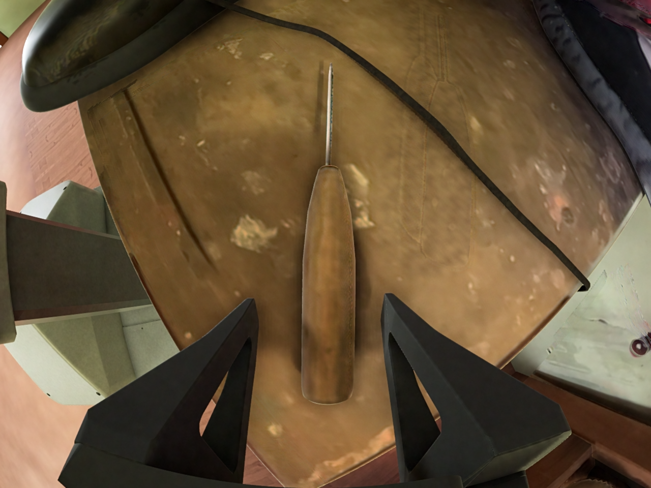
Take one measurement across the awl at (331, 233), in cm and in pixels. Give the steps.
Physical size ≈ 1.8 cm
Opposite edges: (305, 233), (352, 233)
Size in pixels = 352 - 305 = 47 px
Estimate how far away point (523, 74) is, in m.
0.143
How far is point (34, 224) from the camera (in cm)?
24.6
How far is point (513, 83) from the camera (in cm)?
14.2
